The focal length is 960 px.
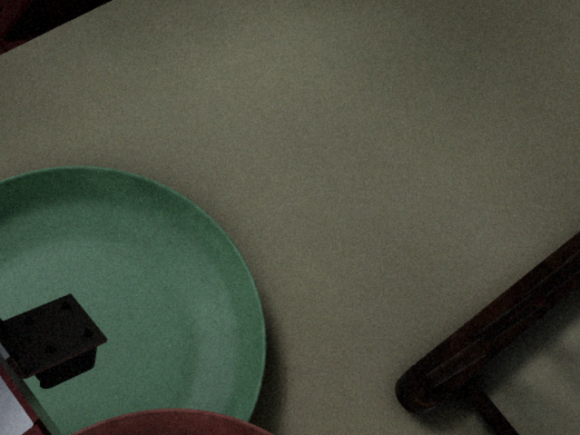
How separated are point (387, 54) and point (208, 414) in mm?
283

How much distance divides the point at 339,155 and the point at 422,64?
0.09 m

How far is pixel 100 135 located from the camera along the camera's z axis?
0.56 m

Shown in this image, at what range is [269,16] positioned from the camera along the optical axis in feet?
2.03

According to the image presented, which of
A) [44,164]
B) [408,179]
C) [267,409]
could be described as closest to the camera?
[267,409]

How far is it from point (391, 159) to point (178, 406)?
200 millimetres

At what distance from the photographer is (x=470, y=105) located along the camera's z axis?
2.026ft

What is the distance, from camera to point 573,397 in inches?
21.68

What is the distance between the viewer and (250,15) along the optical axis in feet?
2.02

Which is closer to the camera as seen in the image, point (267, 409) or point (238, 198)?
point (267, 409)

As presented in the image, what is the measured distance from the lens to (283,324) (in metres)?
0.54

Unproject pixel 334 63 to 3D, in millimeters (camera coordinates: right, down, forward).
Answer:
(29, -99, 613)

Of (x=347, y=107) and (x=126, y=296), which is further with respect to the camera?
(x=347, y=107)

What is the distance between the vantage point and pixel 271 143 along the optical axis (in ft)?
1.91

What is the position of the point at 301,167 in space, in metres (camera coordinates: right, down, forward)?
(0.007, -0.030, 0.579)

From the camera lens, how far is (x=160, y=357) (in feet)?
1.69

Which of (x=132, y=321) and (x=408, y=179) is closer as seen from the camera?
(x=132, y=321)

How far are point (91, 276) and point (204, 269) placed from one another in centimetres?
6.1

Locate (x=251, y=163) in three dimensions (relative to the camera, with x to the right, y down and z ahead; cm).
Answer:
(-2.3, -3.3, 57.5)

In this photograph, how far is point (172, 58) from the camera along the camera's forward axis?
1.949 feet

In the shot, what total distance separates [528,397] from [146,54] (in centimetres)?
30.6

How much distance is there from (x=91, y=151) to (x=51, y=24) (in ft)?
2.29

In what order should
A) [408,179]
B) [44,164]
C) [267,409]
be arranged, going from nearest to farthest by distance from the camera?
[267,409] → [44,164] → [408,179]
